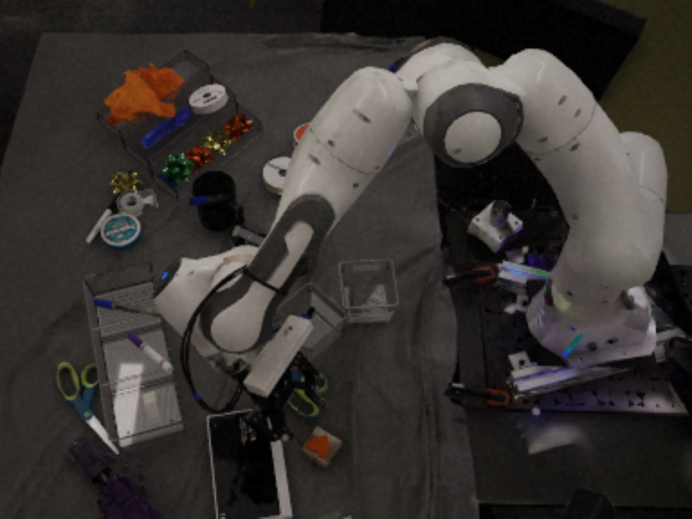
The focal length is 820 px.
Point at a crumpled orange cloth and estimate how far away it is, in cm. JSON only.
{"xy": [139, 92], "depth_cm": 166.9}
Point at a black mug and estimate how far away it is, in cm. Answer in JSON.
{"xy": [218, 182], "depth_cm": 161.6}
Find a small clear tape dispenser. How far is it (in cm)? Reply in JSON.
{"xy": [134, 197], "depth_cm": 166.3}
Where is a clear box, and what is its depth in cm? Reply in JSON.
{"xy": [361, 273], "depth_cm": 153.0}
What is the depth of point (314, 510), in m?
1.334
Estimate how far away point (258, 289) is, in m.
1.053
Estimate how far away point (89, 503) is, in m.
1.325
